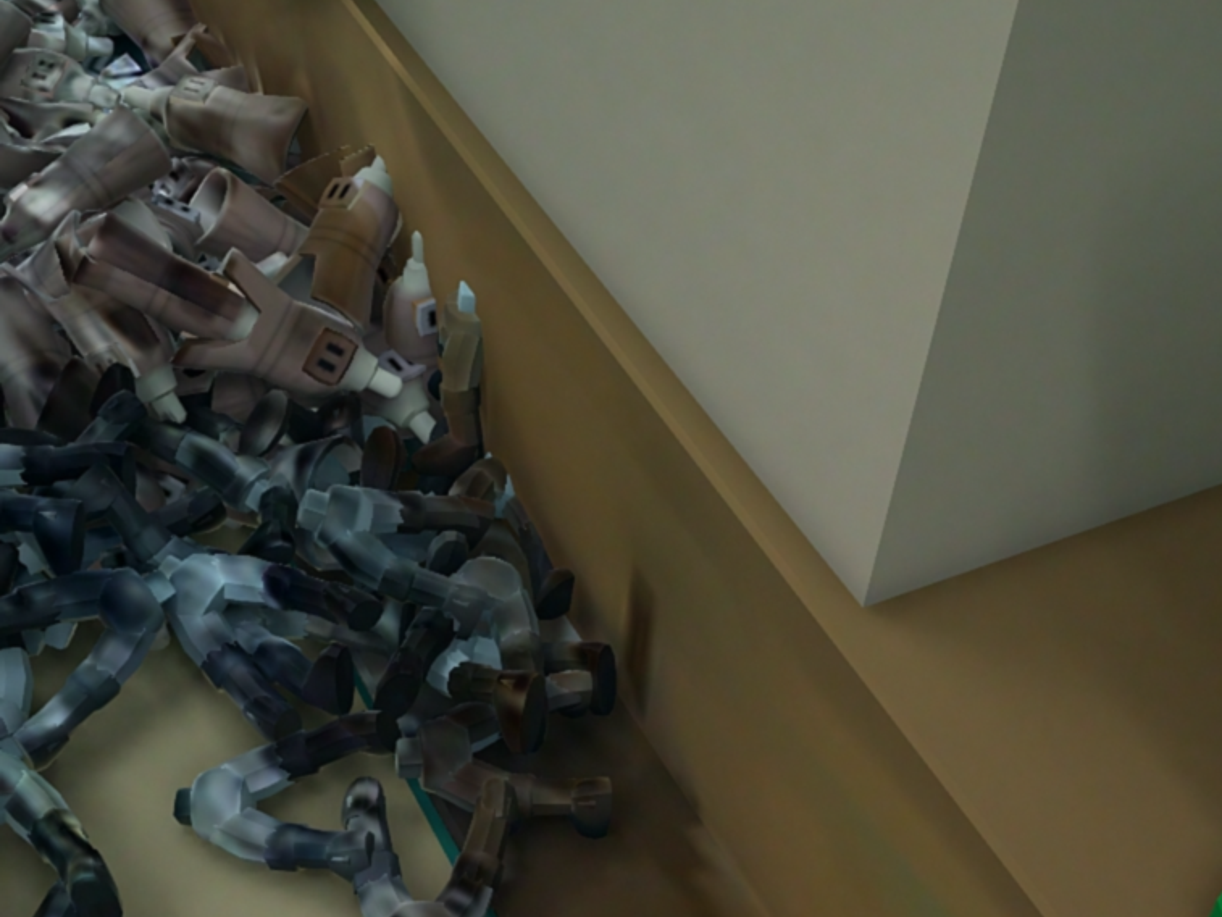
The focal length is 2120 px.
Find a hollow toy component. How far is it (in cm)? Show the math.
Location: (270, 129)
Edges: (148, 112), (298, 144)
Apparent size = sqrt((298 - 148)^2 + (144 - 112)^2) = 153 px
Real size ≈ 3.9 cm
Depth = focal length * real size / apparent size = 2120 * 3.9 / 153 = 54.0 cm
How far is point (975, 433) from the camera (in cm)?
36.9
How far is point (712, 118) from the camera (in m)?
0.387
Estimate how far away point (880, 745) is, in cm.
37.5
